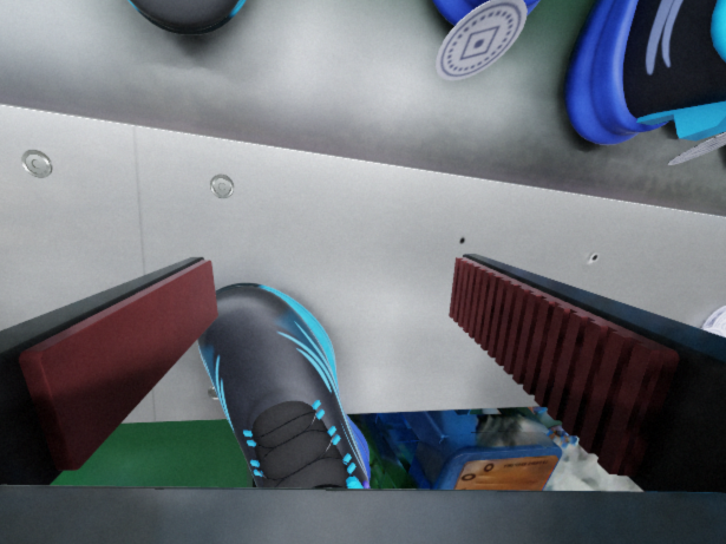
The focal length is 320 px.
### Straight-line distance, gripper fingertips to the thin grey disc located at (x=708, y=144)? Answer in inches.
13.8

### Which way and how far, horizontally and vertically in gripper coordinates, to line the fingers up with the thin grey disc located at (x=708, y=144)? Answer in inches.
right: 11.9, up: 2.8

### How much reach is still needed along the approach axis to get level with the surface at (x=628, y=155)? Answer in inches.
7.5

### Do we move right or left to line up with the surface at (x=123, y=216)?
left

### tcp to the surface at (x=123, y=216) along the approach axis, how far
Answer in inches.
3.9

